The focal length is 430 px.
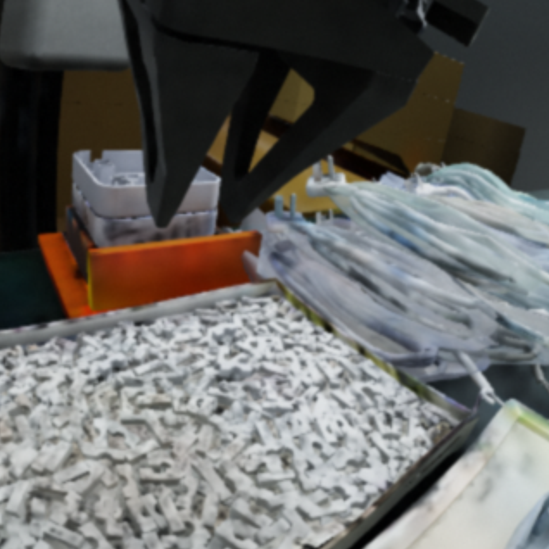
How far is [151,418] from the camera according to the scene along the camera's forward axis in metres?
0.193

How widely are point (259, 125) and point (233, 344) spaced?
15.8cm

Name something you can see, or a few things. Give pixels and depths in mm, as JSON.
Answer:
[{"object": "bagged white cord", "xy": [449, 299], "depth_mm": 262}]

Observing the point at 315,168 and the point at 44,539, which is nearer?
the point at 44,539

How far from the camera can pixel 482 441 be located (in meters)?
0.201

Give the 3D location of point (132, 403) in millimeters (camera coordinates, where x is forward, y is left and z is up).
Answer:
(207, 72, -66)

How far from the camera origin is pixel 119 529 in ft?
0.466

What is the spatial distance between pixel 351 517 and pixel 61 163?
77.50 inches

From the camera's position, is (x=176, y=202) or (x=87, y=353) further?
(x=87, y=353)

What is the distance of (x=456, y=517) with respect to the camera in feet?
0.534

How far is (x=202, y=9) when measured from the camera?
64mm

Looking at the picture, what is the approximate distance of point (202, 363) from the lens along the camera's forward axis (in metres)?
0.244

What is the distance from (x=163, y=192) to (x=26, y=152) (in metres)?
0.533

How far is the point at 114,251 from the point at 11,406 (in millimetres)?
127

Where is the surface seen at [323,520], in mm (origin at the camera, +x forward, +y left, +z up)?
(153, -17, -98)

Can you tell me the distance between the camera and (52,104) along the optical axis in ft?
1.679

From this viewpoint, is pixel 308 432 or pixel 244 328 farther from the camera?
pixel 244 328

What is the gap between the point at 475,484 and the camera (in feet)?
0.591
